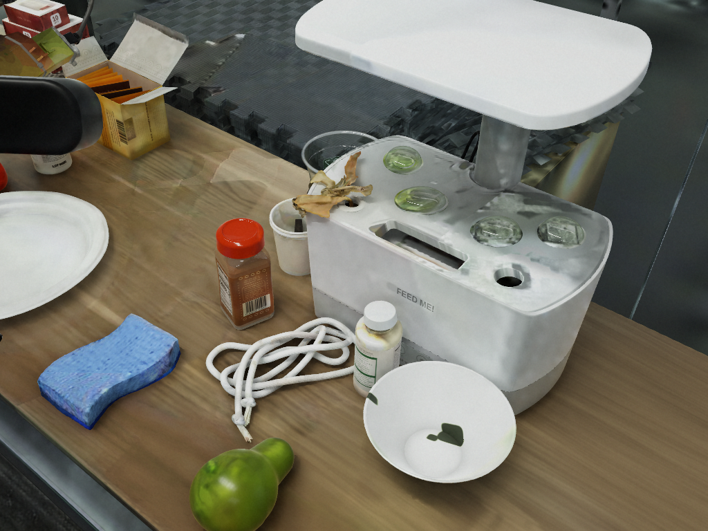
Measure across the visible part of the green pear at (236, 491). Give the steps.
Physical span ≈ 7.7 cm
Opposite edges: (190, 506), (284, 477)
Span in the image = √((284 − 190)² + (506 − 477)²) = 98 px
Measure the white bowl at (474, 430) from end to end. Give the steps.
Physical span ≈ 12.3 cm
Opposite edges: (366, 397), (512, 446)
Span in the image = √((512 − 366)² + (446 − 397)²) = 154 px
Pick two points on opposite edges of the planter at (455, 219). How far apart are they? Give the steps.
Physical span ≈ 26.0 cm
Opposite edges: (325, 168), (593, 274)
Span in the image = √((593 − 325)² + (274 − 168)²) = 288 px
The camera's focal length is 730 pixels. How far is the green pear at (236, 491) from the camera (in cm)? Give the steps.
Distance from the camera = focal length × physical span / span in the image = 730 × 7.7 / 98 = 57.4 cm
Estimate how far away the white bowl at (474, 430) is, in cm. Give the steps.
Distance from the camera = focal length × physical span / span in the image = 730 × 12.3 / 154 = 58.3 cm
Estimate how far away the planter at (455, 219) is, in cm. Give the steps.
Distance from the camera = focal length × physical span / span in the image = 730 × 26.0 / 288 = 65.9 cm
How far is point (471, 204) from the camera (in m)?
0.652
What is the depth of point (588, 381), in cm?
68.7
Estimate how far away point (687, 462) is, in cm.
62.1
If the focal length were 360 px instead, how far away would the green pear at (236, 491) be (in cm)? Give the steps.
Distance from the camera = focal length × physical span / span in the image = 360 × 7.7 / 98 = 28.3 cm
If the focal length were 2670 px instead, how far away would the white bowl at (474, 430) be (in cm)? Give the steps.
Distance from the camera = focal length × physical span / span in the image = 2670 × 12.3 / 154 = 213.3 cm
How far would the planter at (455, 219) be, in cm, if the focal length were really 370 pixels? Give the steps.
Distance from the camera = focal length × physical span / span in the image = 370 × 26.0 / 288 = 33.4 cm
